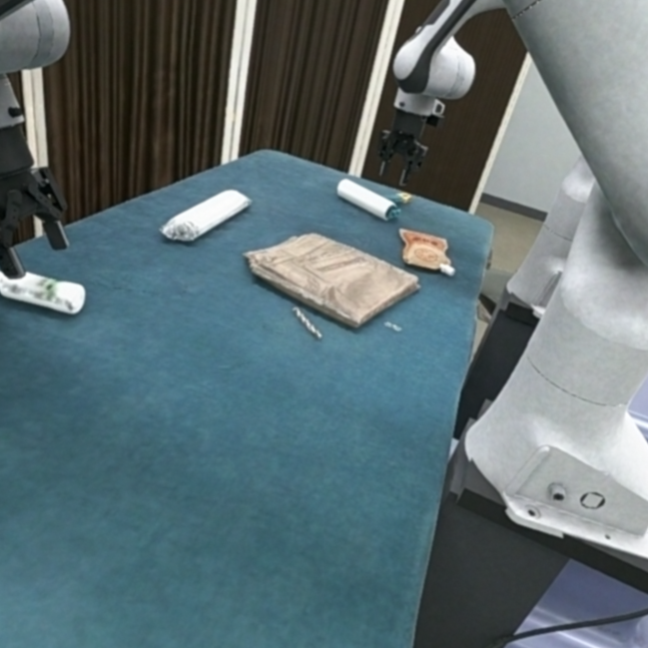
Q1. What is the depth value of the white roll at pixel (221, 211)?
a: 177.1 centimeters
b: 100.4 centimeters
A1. b

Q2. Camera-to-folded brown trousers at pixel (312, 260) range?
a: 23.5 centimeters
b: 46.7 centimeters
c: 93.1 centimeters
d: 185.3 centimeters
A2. c

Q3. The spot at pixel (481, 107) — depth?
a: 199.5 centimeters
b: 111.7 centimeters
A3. a

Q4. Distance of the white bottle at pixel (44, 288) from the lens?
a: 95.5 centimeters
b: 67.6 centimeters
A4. b

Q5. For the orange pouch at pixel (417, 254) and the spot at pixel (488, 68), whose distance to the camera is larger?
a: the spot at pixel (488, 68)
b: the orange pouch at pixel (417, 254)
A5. a

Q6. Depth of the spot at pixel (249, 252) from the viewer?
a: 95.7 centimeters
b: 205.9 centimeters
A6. a

